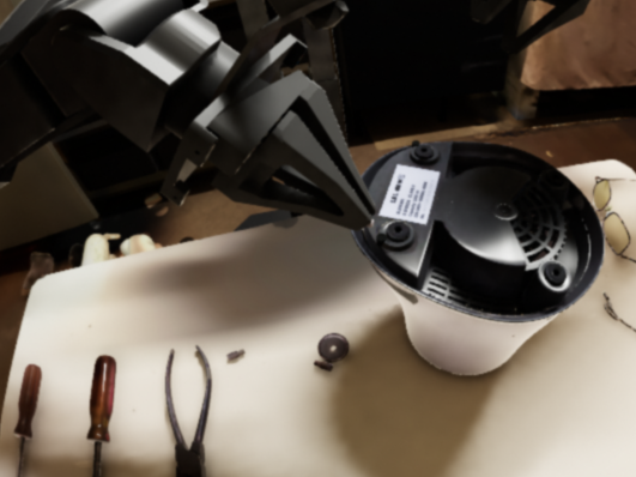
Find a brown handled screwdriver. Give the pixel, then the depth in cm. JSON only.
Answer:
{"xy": [28, 393], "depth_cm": 36.2}

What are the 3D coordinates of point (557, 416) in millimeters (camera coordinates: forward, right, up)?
(311, 224, -158)

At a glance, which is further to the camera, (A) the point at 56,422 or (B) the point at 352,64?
(B) the point at 352,64

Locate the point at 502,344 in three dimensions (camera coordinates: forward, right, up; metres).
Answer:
(0.290, 0.144, -0.080)

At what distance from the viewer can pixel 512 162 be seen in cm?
32.4

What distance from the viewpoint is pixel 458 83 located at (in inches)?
65.65

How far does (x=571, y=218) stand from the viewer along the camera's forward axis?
11.29 inches

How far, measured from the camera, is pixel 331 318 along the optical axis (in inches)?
16.27

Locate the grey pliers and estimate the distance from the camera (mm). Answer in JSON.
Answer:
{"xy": [193, 469], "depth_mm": 311}

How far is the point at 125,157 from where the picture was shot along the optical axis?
5.473 ft

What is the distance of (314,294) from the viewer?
0.435 meters

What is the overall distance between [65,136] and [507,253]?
5.865 ft

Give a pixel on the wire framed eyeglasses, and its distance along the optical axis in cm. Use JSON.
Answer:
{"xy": [615, 231], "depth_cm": 41.3}

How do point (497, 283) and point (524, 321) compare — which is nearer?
point (524, 321)

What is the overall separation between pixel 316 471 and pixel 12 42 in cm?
40.2

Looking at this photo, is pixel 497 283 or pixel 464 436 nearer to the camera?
pixel 497 283

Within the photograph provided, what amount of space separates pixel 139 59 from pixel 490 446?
1.240 feet

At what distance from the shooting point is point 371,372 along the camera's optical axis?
1.212ft

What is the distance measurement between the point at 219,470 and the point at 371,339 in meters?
0.190

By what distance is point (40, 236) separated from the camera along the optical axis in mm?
1548
